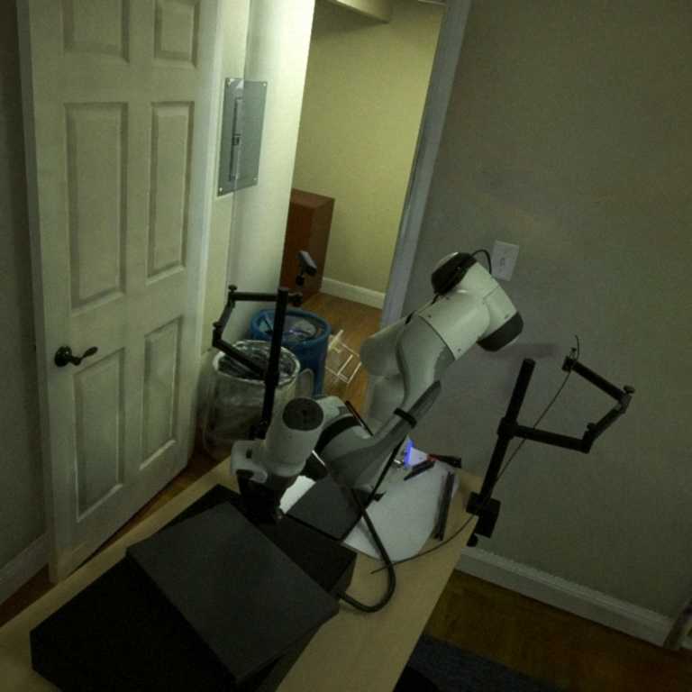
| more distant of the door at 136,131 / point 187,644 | the door at 136,131 |
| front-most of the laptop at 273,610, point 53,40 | the laptop at 273,610 |
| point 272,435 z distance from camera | 41 inches |
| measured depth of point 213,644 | 38 inches |
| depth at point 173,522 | 49 inches |
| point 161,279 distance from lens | 87 inches |
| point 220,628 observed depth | 40 inches |
